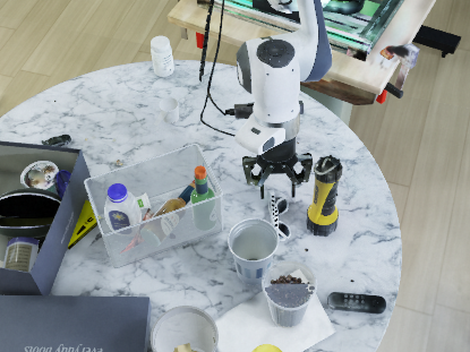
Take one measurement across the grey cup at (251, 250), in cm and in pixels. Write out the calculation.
True span ≈ 9.0 cm
Edges: (227, 241), (272, 258)
Apparent span = √((272 − 227)² + (258 − 241)²) = 48 px
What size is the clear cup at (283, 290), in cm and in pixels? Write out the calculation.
True span ≈ 9.3 cm
Edges: (261, 279), (309, 303)
Apparent span = √((309 − 261)² + (303 − 279)²) = 54 px
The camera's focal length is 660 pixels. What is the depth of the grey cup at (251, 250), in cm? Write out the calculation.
Depth = focal length × true span ÷ apparent span = 660 × 9.0 ÷ 48 = 123.8 cm
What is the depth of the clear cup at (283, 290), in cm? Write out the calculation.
Depth = focal length × true span ÷ apparent span = 660 × 9.3 ÷ 54 = 113.7 cm
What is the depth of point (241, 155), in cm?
153.2
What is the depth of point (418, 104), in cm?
253.4
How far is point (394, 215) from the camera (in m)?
1.39
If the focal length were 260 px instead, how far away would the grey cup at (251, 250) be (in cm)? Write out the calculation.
Depth = focal length × true span ÷ apparent span = 260 × 9.0 ÷ 48 = 48.8 cm
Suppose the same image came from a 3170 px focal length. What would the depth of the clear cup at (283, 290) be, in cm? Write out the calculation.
Depth = focal length × true span ÷ apparent span = 3170 × 9.3 ÷ 54 = 545.9 cm
